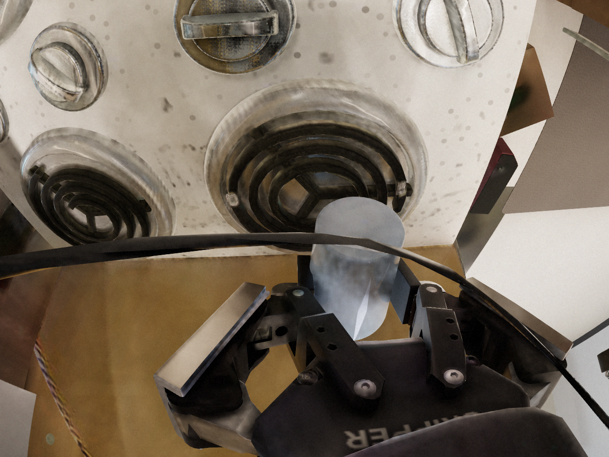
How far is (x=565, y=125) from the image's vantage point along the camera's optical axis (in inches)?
28.06

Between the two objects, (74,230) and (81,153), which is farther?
(74,230)

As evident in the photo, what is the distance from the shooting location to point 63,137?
0.468ft

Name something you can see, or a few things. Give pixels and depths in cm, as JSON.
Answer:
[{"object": "stove knob", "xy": [55, 67], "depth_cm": 10.5}]

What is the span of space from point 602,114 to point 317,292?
3.863 feet

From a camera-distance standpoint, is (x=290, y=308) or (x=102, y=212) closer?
(x=290, y=308)

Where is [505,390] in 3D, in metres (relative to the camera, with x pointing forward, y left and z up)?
(0.069, -0.058, -0.047)

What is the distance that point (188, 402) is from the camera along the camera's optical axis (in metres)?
0.070

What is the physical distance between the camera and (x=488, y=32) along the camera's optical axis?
10.0cm

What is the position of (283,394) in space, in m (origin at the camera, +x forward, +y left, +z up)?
(0.077, 0.006, -0.045)

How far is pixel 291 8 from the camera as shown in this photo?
104 millimetres

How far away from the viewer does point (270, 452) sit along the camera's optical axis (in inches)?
2.35

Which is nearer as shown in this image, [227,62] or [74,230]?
[227,62]

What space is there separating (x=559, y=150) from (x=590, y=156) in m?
0.188

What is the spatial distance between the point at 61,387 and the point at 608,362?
0.433 meters

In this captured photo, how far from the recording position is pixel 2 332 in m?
0.171

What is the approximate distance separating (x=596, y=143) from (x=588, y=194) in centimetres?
31.3

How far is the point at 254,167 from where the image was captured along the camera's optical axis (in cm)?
17.1
